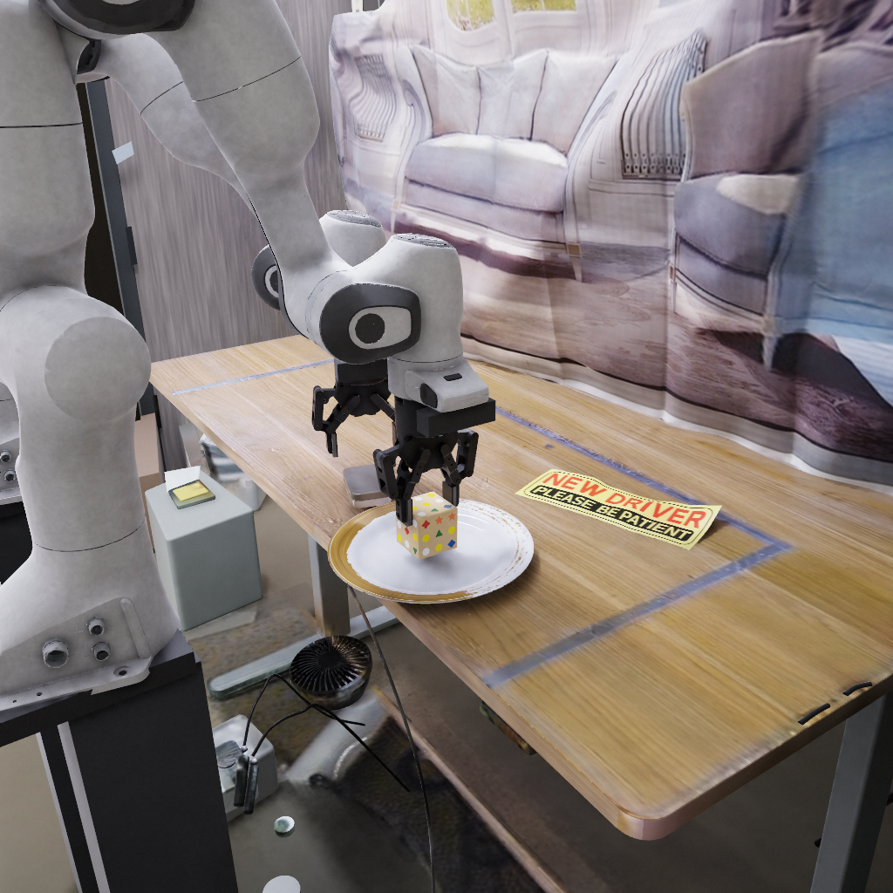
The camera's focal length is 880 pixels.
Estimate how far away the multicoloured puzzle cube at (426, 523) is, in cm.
115.5
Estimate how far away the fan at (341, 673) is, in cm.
229.7
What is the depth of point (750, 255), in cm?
127.5
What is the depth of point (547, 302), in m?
1.620
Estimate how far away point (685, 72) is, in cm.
124.8
